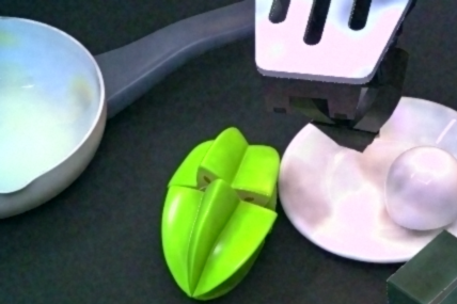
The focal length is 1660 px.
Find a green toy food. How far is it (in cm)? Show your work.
Position in the image: (205, 265)
Endpoints: (176, 282), (233, 189)
Apparent size = √((233 − 176)² + (282 − 189)²) = 109 px
Physical size ≈ 4.6 cm
Depth = focal length × physical size / apparent size = 1660 × 4.6 / 109 = 70.1 cm
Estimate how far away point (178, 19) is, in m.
0.835
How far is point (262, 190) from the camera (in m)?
0.703
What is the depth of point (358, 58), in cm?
59.2
